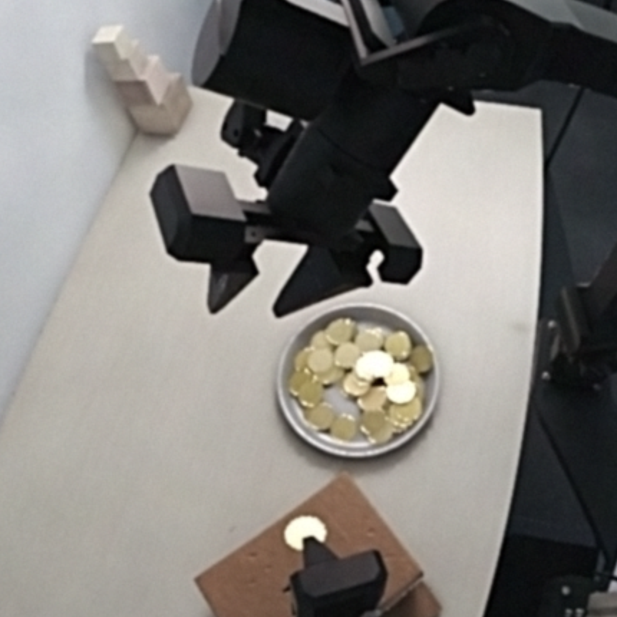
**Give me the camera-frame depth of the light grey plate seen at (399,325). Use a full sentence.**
The range from the camera to the light grey plate seen at (399,325) is 0.778 meters.

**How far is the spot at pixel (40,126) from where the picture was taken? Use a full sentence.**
Looking through the camera, the spot at pixel (40,126) is about 0.763 meters away.

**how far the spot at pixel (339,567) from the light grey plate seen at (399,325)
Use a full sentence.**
As the crow flies, the spot at pixel (339,567) to the light grey plate seen at (399,325) is 0.451 meters.

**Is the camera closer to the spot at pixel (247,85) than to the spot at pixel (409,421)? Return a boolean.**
true

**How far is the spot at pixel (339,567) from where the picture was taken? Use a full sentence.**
Looking through the camera, the spot at pixel (339,567) is about 0.361 meters away.

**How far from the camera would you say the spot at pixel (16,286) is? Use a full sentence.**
From the viewpoint of this photo, the spot at pixel (16,286) is 0.772 meters away.

